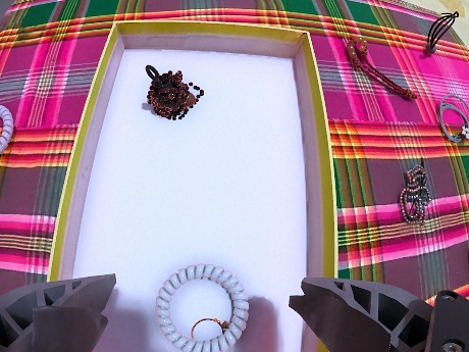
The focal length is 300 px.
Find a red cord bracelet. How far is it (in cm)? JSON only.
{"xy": [353, 42], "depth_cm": 24.2}
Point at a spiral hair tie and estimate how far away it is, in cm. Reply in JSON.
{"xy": [232, 281], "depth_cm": 15.8}
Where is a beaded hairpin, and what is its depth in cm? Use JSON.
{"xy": [418, 184], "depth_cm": 19.2}
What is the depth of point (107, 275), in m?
0.112
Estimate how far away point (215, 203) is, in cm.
18.7
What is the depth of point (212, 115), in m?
0.213
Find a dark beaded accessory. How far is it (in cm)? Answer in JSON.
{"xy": [162, 91], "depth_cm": 19.9}
